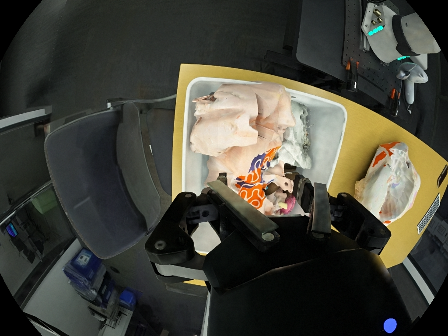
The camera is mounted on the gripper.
Q1. Is the point at (206, 185) positioned less than 40 centimeters from the arm's fingertips? (yes/no)
A1. yes

Q2. Is the white towel @ (299, 158) positioned less than 30 centimeters from the arm's fingertips? (yes/no)
A2. yes

Q3. Is the point at (175, 171) positioned less than 14 centimeters from the arm's fingertips? (yes/no)
A3. no

Q4. Is the point at (229, 117) positioned less than 22 centimeters from the arm's fingertips? (yes/no)
A4. yes

